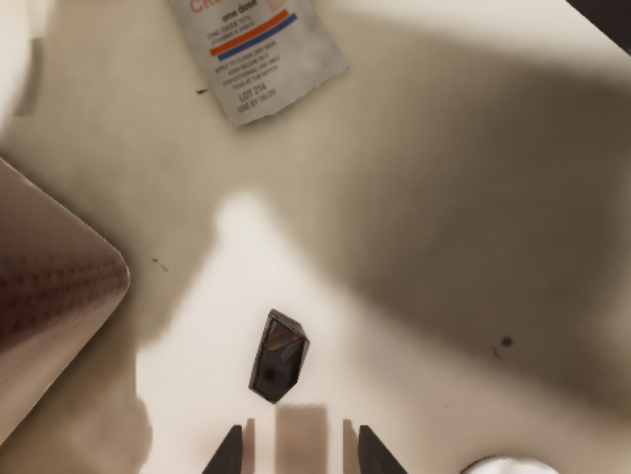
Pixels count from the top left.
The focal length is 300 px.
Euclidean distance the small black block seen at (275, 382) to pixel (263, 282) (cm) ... 4.8
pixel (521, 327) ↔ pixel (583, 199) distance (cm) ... 6.5
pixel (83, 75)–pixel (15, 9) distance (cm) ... 5.2
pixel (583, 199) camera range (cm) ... 15.2
